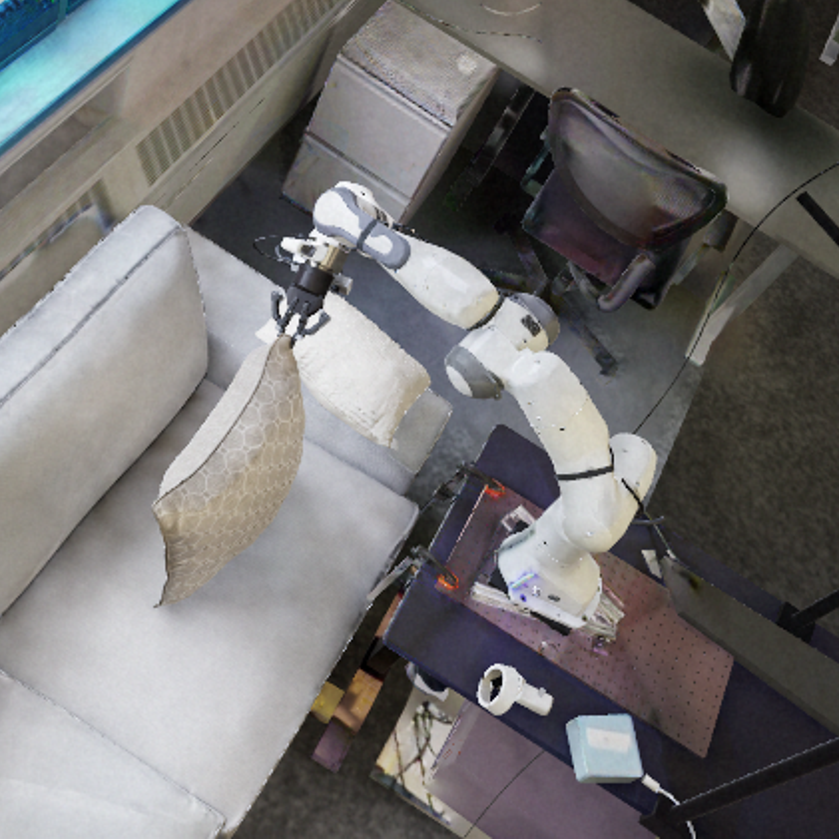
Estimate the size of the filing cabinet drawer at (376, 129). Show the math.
Physical size ≈ 37.9 cm
Opposite edges: (323, 96), (434, 165)
Apparent size = √((434 − 323)² + (165 − 96)²) = 131 px
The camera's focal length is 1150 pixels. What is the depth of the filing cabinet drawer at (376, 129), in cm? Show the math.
Distance = focal length × physical size ÷ apparent size = 1150 × 37.9 ÷ 131 = 332.7 cm
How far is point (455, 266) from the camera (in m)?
2.027
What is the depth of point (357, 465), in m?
2.793
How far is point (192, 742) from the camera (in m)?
2.307
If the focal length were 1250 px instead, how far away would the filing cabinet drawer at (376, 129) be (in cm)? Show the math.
Distance = focal length × physical size ÷ apparent size = 1250 × 37.9 ÷ 131 = 361.6 cm
